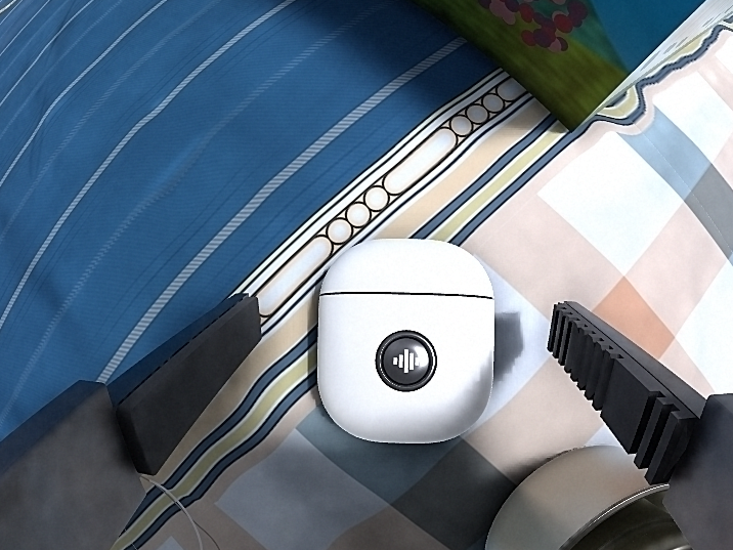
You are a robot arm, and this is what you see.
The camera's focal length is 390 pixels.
[request] In this wrist-cam shot, is the spot at (439,212) on the left or the right side of the fingers?
[reply] Right
[request] How far away is the spot at (268,153) from the hand's fingertips?
[reply] 76 millimetres
[request] To grab the spot at (22,280), do I steer left or right?
[reply] Left
